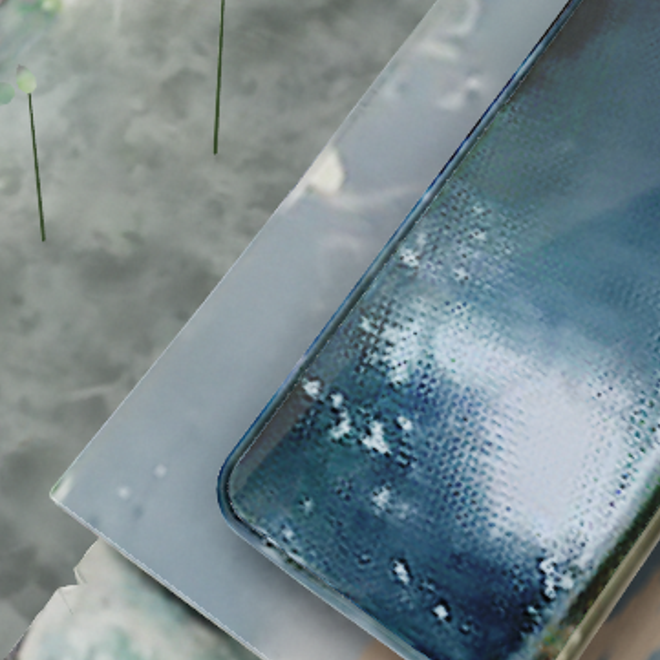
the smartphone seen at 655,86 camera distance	36.0 cm
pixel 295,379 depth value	35.8 cm
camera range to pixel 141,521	36.8 cm
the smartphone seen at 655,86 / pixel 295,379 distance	9.5 cm
